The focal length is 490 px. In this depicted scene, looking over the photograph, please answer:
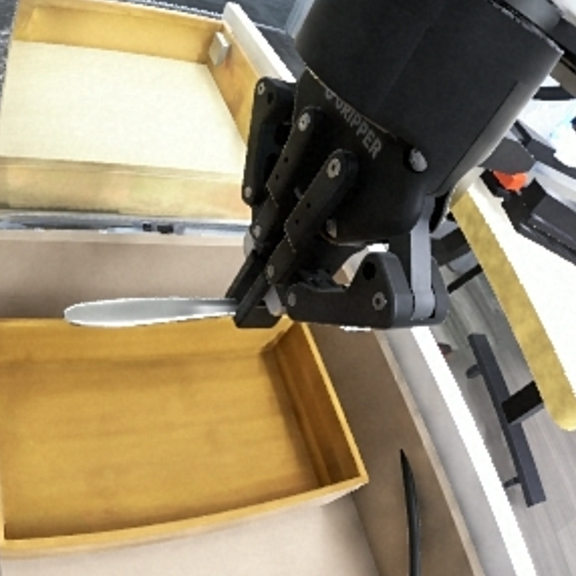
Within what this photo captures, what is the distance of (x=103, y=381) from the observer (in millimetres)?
357

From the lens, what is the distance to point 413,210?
0.459 ft

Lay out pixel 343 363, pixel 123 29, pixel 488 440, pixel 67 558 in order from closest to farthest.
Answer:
pixel 67 558 → pixel 343 363 → pixel 123 29 → pixel 488 440

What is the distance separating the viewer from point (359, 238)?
160 mm

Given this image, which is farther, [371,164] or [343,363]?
[343,363]

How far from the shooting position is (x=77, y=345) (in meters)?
0.34

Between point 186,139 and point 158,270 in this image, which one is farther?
point 186,139

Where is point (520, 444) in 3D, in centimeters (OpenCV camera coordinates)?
(78.1, 51.6, 146.0)

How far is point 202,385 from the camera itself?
1.302ft

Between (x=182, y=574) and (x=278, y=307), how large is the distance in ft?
0.74

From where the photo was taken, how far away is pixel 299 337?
41.3 centimetres

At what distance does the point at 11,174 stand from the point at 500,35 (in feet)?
1.11

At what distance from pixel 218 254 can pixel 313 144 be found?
0.707 ft

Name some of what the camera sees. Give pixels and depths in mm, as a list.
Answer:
- power cord [405, 468]: 344 mm

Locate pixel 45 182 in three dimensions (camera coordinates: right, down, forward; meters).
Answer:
(-0.185, -0.081, 0.338)

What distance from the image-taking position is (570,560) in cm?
140.2

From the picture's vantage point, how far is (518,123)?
0.43 meters

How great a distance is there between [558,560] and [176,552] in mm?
1688
